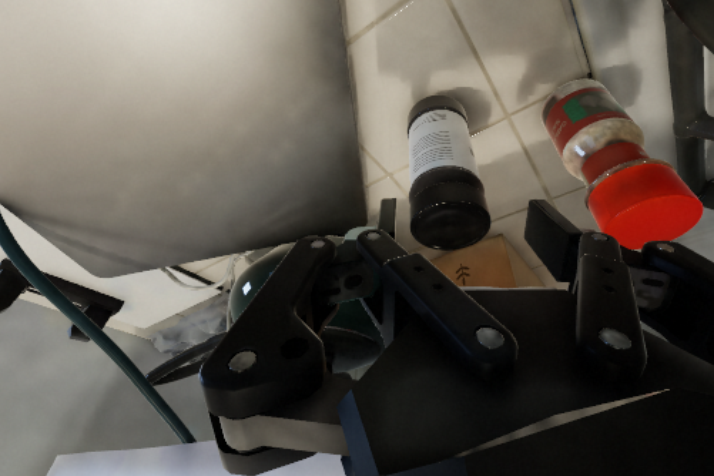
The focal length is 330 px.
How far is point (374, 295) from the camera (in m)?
0.119
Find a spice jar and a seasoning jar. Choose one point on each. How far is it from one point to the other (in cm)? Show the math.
Spice jar: at (593, 116), depth ≈ 20.0 cm
Seasoning jar: at (431, 141), depth ≈ 20.4 cm
Gap across the image ≈ 9.8 cm
Depth gap = 20.4 − 20.0 = 0.4 cm
Total distance = √(gap across the image² + depth gap²) = √(9.8² + 0.4²) = 9.8 cm
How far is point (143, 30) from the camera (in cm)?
17.3
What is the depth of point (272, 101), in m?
0.216
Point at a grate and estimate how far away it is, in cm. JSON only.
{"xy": [691, 84], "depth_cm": 23.9}
